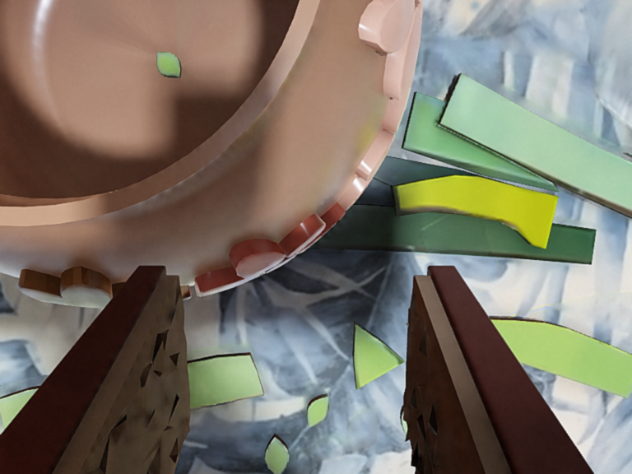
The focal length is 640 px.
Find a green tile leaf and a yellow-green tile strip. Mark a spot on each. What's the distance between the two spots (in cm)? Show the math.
Green tile leaf: pixel (164, 62), depth: about 26.6 cm
Yellow-green tile strip: pixel (504, 199), depth: about 28.6 cm
Difference in the image plane: about 15.8 cm
Depth difference = 28.6 - 26.6 = 2.0 cm
Total distance = sqrt(difference in the image plane^2 + depth difference^2) = sqrt(15.8^2 + 2.0^2) = 15.9 cm
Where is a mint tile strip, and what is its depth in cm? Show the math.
Location: (565, 151)
Edge pixels: (532, 171), (556, 125)
Size in pixels = sqrt((556 - 532)^2 + (171 - 125)^2) = 52 px
Real size: about 2.3 cm
Depth = focal length * real size / size in pixels = 640 * 2.3 / 52 = 28.3 cm
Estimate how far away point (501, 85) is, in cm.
28.8
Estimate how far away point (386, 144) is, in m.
0.17
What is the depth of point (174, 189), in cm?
11.6
